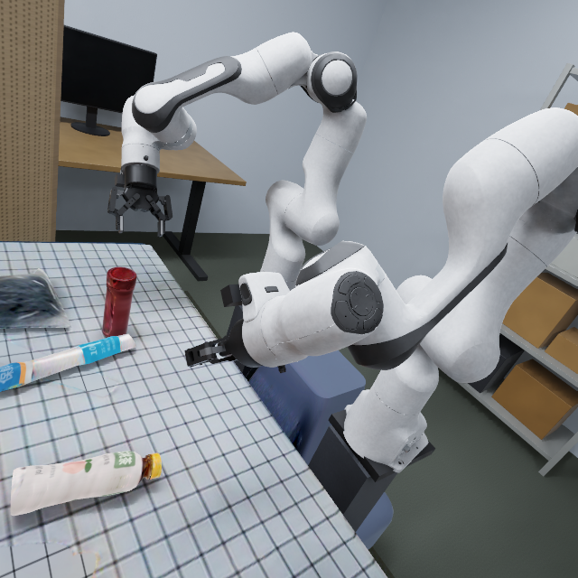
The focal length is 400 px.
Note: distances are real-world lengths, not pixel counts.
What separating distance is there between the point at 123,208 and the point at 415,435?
2.800 feet

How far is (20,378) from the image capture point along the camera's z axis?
75.4cm

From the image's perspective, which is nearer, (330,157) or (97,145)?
(330,157)

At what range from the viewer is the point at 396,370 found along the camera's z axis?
79.5 cm

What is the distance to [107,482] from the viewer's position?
0.621 meters

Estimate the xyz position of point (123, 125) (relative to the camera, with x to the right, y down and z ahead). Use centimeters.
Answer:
(-39.9, -39.2, 96.4)

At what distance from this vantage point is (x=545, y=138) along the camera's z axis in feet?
1.623

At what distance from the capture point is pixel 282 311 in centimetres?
46.6

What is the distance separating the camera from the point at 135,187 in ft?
3.161

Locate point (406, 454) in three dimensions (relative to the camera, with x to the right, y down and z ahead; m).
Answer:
(0.266, 0.374, 0.905)

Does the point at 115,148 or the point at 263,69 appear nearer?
the point at 263,69

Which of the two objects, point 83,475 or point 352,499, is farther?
point 352,499

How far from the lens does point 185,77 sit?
865 millimetres

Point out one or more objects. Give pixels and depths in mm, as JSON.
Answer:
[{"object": "clear plastic bag", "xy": [35, 293], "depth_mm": 962}, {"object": "dark red thermos", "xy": [119, 316], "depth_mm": 925}, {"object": "white bottle", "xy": [51, 483], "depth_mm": 587}]

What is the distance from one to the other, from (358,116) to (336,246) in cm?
58.9

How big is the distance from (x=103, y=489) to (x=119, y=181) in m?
0.710

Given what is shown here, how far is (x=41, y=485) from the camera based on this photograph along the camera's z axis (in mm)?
579

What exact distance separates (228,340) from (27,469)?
0.357m
